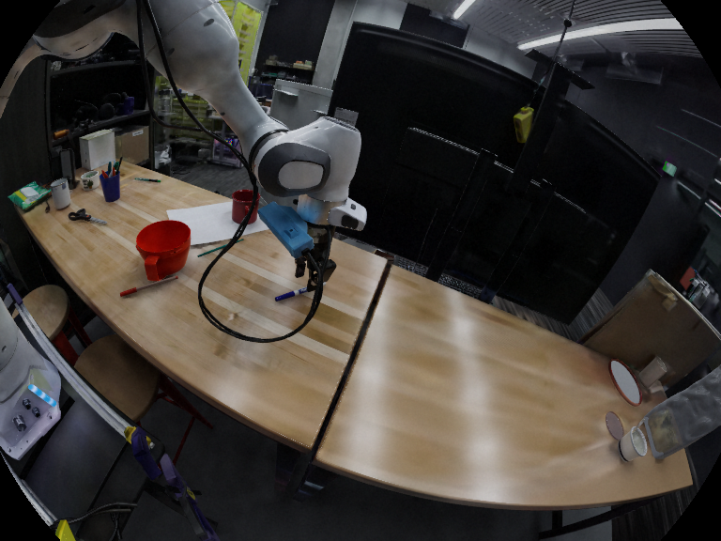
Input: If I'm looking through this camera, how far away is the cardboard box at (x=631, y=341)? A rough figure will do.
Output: About 68cm.
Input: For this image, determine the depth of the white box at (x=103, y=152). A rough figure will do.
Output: About 83cm.
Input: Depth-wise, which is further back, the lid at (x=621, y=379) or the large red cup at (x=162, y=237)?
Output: The lid.
